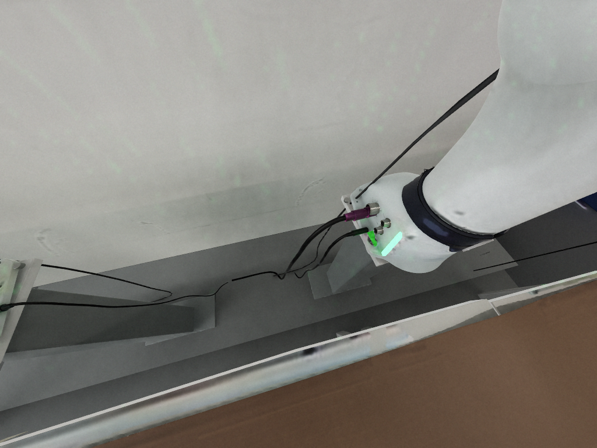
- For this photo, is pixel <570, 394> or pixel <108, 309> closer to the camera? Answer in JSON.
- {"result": "pixel <570, 394>"}
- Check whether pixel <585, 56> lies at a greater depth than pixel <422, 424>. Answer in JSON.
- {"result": false}
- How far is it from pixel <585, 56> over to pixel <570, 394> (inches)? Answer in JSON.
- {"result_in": 11.4}
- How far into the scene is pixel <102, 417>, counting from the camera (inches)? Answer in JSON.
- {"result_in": 6.7}
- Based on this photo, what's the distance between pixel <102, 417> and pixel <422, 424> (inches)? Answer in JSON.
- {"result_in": 12.0}
